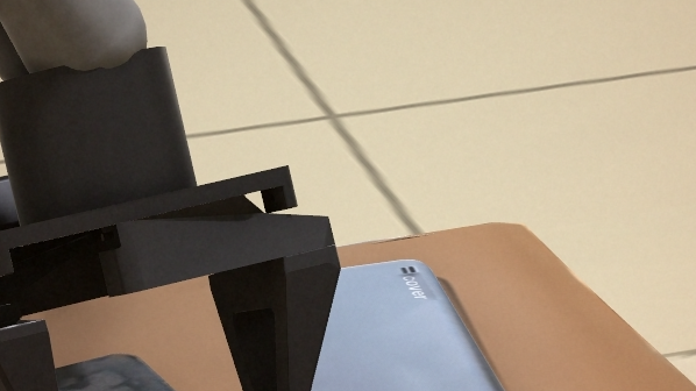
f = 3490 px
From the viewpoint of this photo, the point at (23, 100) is 42.1 inches away.
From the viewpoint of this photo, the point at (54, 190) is 42.0 inches away.
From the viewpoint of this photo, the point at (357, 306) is 48.7 inches away.
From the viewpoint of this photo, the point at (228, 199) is 42.2 inches away.
